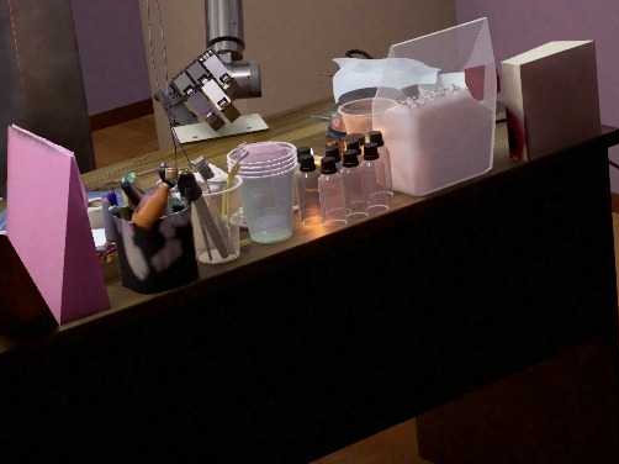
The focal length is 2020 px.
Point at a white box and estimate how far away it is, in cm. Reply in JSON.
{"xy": [538, 83], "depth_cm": 309.7}
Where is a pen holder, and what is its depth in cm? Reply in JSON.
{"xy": [168, 263], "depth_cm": 274.8}
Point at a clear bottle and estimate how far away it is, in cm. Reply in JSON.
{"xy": [354, 186], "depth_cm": 292.5}
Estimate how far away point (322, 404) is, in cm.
301.6
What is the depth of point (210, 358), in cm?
287.4
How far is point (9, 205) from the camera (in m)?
2.785
